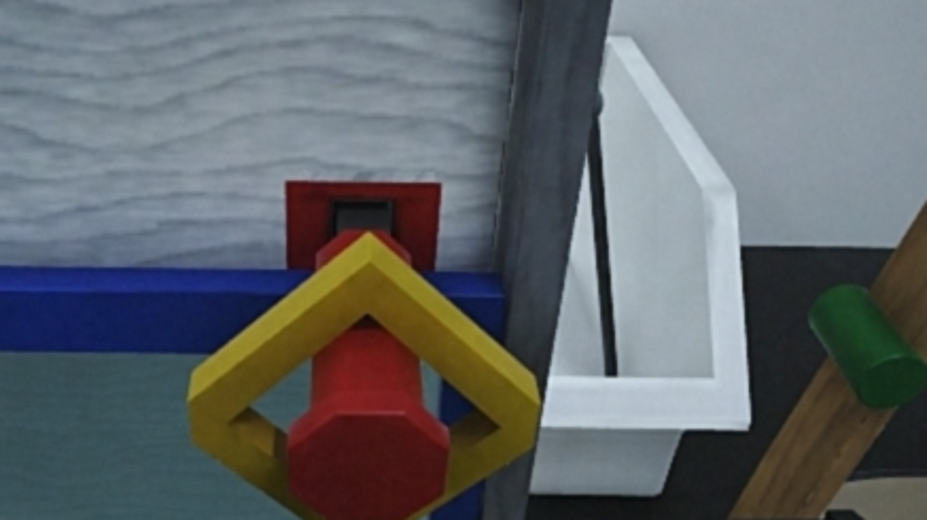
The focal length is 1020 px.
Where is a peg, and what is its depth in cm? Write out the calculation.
Pixel: (395, 442)
Edge pixels: (296, 419), (436, 419)
Size in pixels = 436 - 296 = 140 px
True size ≈ 1.6 cm
Depth = focal length · true size / size in pixels = 1020 · 1.6 / 140 = 11.7 cm
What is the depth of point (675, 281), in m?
0.382
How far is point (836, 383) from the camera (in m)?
0.164
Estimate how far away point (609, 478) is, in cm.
39.0
